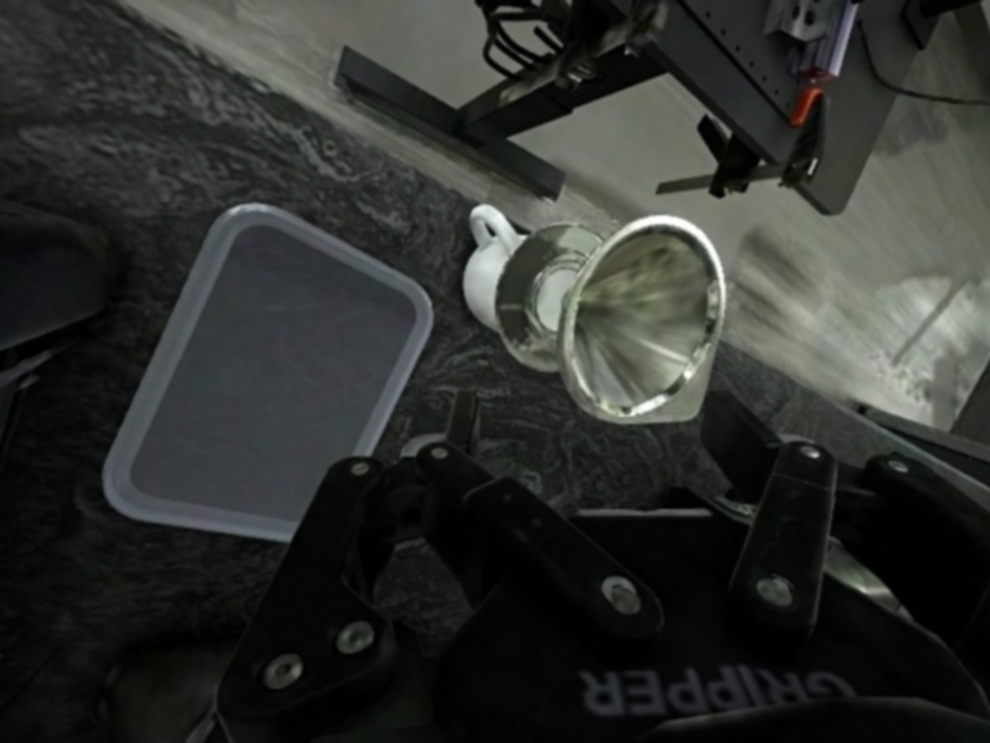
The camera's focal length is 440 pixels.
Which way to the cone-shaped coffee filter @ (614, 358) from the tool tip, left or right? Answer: Right!
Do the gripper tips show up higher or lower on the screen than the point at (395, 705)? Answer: In the frame, the gripper tips appear higher than the point at (395, 705).
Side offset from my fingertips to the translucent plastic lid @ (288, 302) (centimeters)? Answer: Just about 17.9cm left.
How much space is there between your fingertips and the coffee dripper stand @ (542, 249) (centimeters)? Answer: Roughly 13.9cm.
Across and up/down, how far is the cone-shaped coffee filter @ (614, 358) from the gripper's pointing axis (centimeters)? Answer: Move the gripper 3.6cm right and 2.3cm down.
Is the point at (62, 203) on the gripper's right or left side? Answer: Left for the point at (62, 203).
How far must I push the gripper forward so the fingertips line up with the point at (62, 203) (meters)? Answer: 0.109m forward.
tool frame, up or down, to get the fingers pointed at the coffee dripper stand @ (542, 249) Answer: Go up.
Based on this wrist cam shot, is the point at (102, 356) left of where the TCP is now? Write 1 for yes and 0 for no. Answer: 1
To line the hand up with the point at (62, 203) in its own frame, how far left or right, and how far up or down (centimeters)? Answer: Move 26.9cm left and 6.6cm up.
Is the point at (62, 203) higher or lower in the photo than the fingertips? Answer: The point at (62, 203) is higher in the photo.
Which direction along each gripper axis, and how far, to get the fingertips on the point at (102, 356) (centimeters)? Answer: It's 27.3cm left, 2.0cm down and 10.2cm forward.
